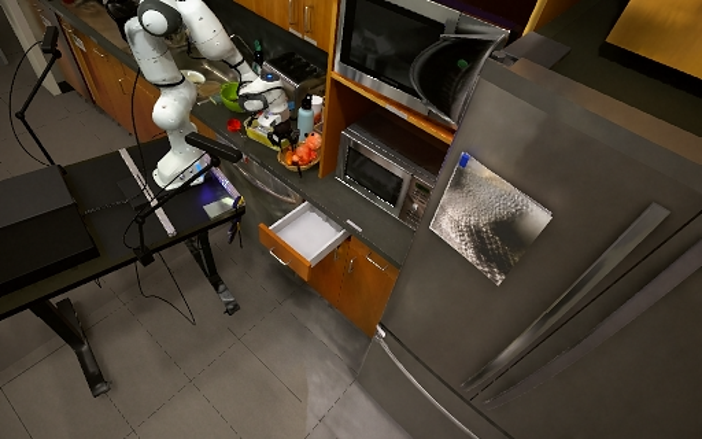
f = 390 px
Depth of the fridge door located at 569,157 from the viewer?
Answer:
around 68 cm
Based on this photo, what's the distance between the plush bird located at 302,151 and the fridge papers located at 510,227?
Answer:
around 111 cm
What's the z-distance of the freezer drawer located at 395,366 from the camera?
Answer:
around 160 cm
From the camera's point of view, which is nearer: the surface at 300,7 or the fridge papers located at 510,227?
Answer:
the fridge papers located at 510,227
